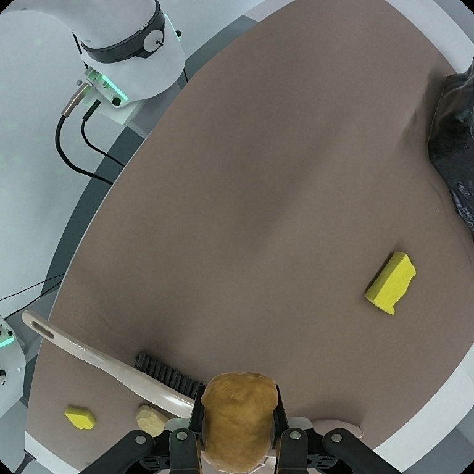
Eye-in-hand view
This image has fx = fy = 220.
[request] From the wrist camera, does the brush at (174,392) show up left or right of the gripper?
a: right b: left
[reply] b: left
[request] wrist view, fingers at the brush at (174,392), up or down?
a: up b: down
[reply] b: down
[request] Moving forward 220 millimeters along where it's aimed, does the hand stay short of the brush at (174,392)?
a: Yes b: No
[reply] b: No
